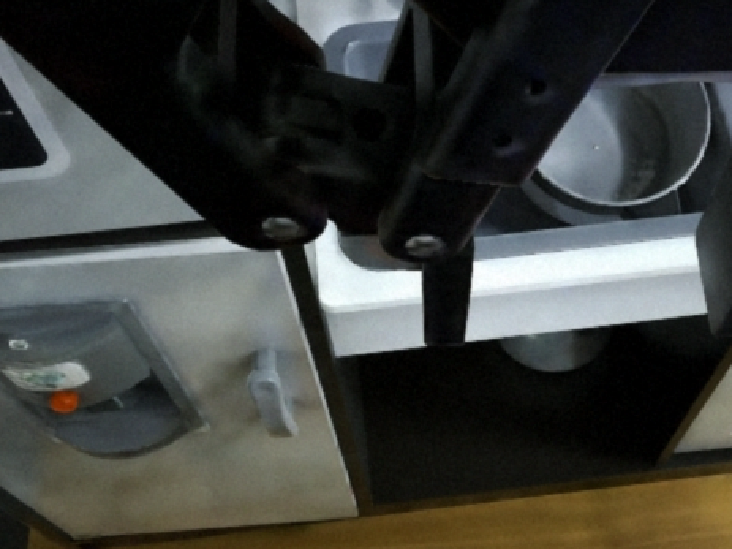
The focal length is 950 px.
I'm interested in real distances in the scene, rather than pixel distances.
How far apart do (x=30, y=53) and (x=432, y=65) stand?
40mm

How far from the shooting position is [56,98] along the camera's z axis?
0.383 meters

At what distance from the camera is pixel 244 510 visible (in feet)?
2.853

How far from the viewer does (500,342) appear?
3.138ft

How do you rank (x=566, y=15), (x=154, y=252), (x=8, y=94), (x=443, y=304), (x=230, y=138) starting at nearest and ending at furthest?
(x=566, y=15) < (x=230, y=138) < (x=443, y=304) < (x=8, y=94) < (x=154, y=252)

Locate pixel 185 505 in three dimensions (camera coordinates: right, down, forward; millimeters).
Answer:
(-161, 206, 846)

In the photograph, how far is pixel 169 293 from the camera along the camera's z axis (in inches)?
19.97

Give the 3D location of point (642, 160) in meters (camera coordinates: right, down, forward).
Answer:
(0.188, -0.077, 0.636)

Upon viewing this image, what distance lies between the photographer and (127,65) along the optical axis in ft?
0.301

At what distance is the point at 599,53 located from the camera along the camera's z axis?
84 mm

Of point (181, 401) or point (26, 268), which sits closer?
point (26, 268)

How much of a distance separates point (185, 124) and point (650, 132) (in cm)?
58.8

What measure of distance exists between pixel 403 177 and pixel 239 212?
0.021m

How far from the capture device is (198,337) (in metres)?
0.555

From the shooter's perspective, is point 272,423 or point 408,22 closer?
point 408,22

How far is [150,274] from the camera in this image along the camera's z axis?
48.9 cm
